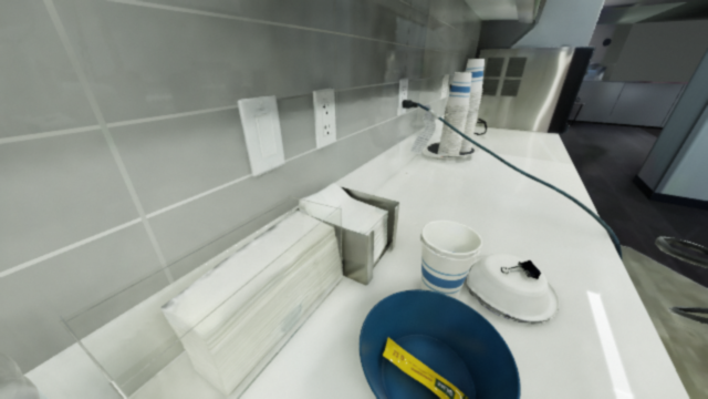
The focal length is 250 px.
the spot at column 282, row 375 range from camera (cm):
33
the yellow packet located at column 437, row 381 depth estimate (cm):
31
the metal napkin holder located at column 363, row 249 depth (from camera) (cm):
43
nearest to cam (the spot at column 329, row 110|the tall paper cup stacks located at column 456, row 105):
spot at column 329, row 110
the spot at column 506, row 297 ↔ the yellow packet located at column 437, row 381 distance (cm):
19
